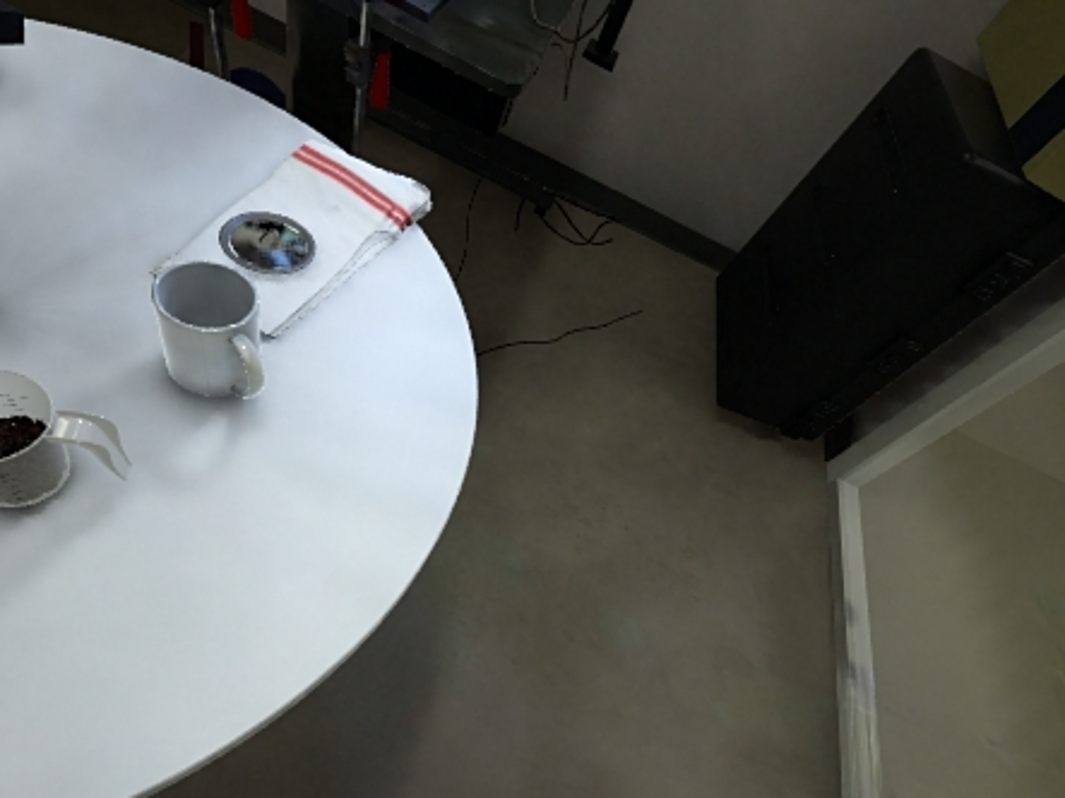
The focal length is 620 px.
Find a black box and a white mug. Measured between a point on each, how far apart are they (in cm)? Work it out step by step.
Black box: at (873, 308), depth ≈ 149.4 cm
White mug: at (193, 335), depth ≈ 52.4 cm
Offset in the image plane ≈ 111.8 cm
Depth offset = 149.4 - 52.4 = 97.0 cm
Straight-line distance = √(offset in the image plane² + depth offset²) = √(111.8² + 97.0²) = 148.0 cm
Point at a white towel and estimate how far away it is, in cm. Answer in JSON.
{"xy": [306, 183], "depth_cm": 76.1}
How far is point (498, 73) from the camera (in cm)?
79.9
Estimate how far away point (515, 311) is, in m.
1.85
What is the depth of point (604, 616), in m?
1.46
